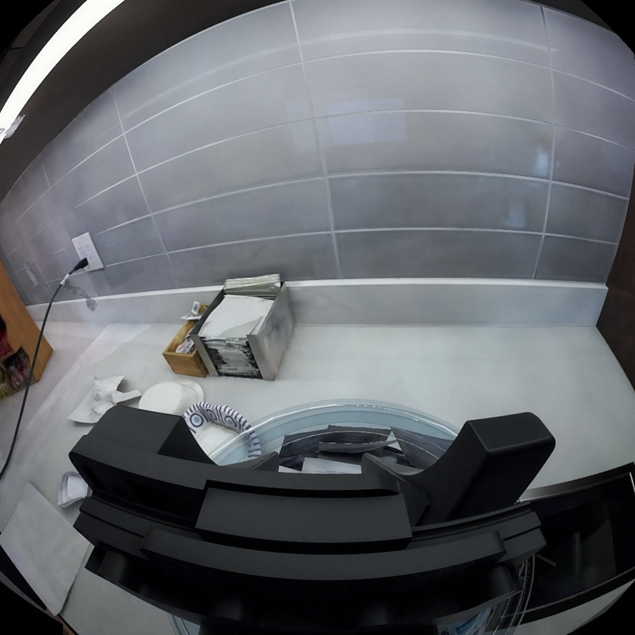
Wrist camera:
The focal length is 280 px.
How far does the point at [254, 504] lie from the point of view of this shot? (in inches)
1.3 inches
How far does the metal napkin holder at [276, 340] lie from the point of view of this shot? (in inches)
20.3 inches
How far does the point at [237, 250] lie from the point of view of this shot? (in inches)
22.1 inches
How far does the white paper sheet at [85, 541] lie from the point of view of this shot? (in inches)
9.7 inches
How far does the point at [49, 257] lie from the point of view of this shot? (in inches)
28.0 inches
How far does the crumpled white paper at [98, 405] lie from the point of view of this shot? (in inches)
18.4 inches
